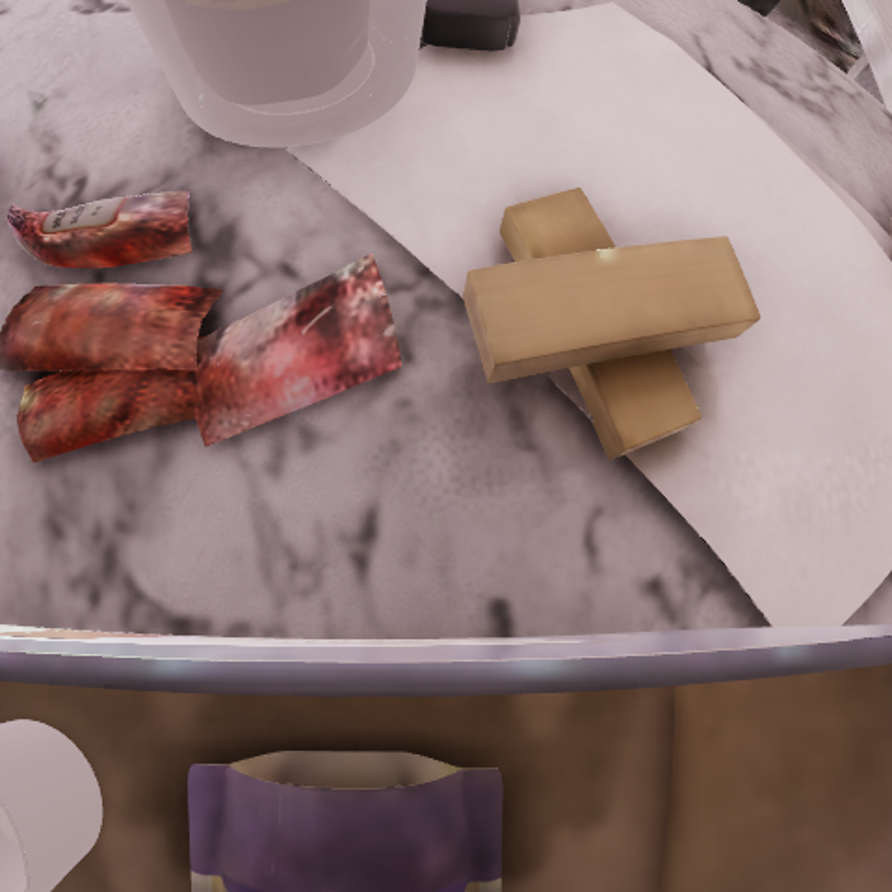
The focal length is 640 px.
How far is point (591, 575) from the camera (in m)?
0.165
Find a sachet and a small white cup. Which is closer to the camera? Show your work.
Sachet: at (316, 342), depth: about 16.7 cm
Small white cup: at (23, 827), depth: about 10.9 cm
Depths: 10.9 < 16.7
Closer to the camera: small white cup
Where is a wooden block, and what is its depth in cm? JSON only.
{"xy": [640, 400], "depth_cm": 15.4}
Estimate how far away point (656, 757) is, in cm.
15.4
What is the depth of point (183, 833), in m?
0.152
